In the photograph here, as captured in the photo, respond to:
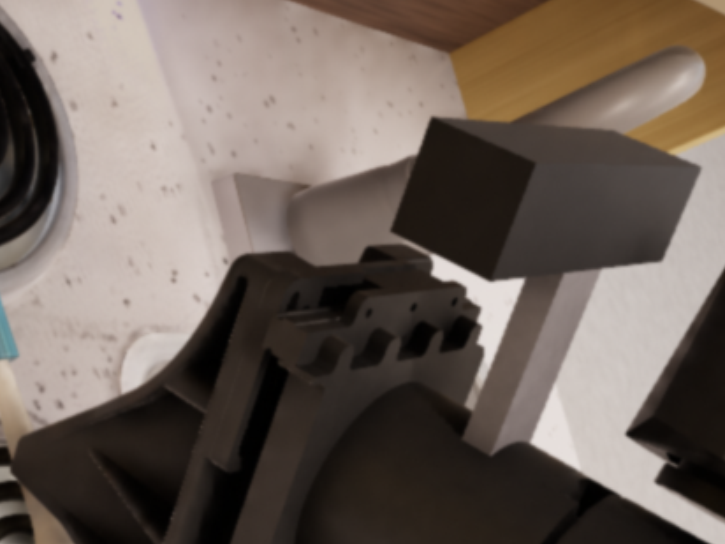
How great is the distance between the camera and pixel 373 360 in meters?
0.328

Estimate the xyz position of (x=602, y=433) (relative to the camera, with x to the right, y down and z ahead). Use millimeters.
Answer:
(370, 251, 2201)

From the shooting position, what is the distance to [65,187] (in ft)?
1.618

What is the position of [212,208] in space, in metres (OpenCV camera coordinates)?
(-0.062, -0.026, 0.579)

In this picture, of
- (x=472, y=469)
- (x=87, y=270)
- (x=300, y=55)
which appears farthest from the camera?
(x=300, y=55)

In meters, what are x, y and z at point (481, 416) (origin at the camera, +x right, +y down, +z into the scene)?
(0.027, 0.033, 0.322)

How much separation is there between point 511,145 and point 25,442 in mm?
182

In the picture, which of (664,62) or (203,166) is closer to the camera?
(664,62)

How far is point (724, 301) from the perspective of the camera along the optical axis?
30.9cm

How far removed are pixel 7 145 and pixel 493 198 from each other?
241mm

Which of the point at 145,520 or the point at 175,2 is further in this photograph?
the point at 175,2

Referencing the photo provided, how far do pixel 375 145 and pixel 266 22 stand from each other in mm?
86

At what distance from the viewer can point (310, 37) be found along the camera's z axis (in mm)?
692

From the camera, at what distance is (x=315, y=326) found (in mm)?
312

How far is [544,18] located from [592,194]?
0.491 metres

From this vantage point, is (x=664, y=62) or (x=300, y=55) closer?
(x=664, y=62)

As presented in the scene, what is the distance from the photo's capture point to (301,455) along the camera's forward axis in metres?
0.316

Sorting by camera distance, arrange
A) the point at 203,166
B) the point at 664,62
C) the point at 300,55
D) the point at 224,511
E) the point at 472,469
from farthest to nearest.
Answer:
the point at 300,55, the point at 203,166, the point at 664,62, the point at 224,511, the point at 472,469

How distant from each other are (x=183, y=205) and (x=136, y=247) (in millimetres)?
40

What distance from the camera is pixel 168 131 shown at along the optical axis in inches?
22.60

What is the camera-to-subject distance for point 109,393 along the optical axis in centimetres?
49.3

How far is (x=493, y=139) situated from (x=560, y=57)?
0.500m

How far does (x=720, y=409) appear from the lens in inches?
11.67
